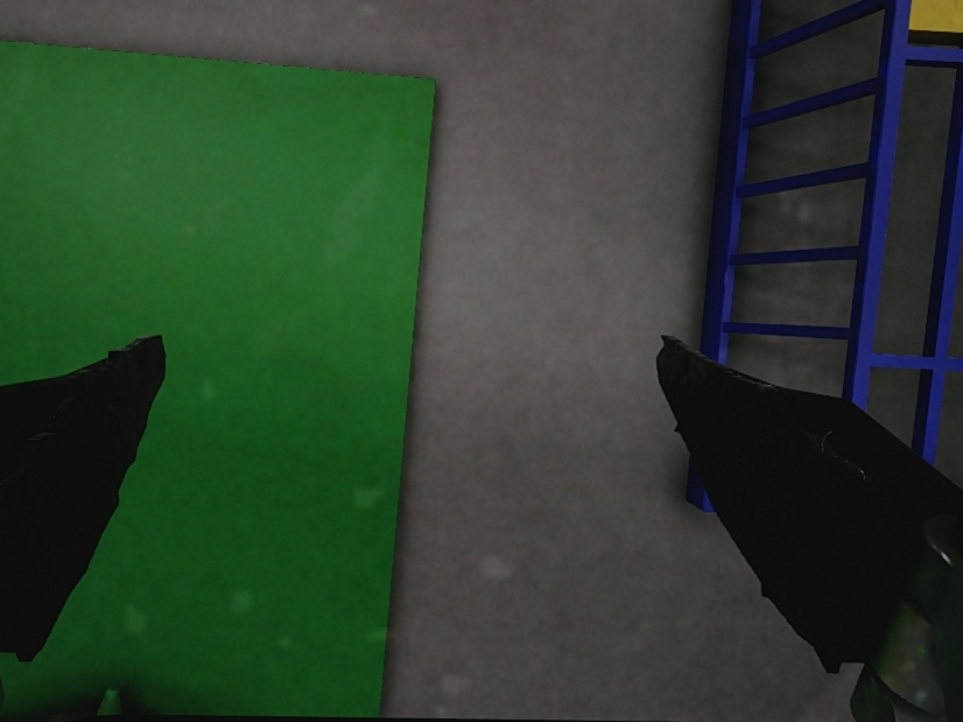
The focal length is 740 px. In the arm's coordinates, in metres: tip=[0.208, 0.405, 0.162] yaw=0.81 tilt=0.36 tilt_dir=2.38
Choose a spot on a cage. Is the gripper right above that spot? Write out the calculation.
Cage: at (935, 4)
Spot straight below the gripper: (399, 324)
Offset right in the image ≈ 0.121 m
Offset up in the image ≈ 0.077 m
Image right, in the arm's axes = (cos(yaw), sin(yaw)) = (cos(0.81), sin(0.81)) = (0.689, 0.724)
Image up, in the arm's axes = (-sin(yaw), cos(yaw)) = (-0.724, 0.689)
Move = offset right × image right + offset up × image up = 0.121 × (0.689, 0.724) + 0.077 × (-0.724, 0.689) = (0.028, 0.141) m
Target = tip + move = (0.208, 0.405) + (0.028, 0.141) = (0.236, 0.546) m
Length of the move = √(0.028² + 0.141²) = 0.144 m
Lined up (within 0.02 m)? 0.144 ≥ 0.02, so no
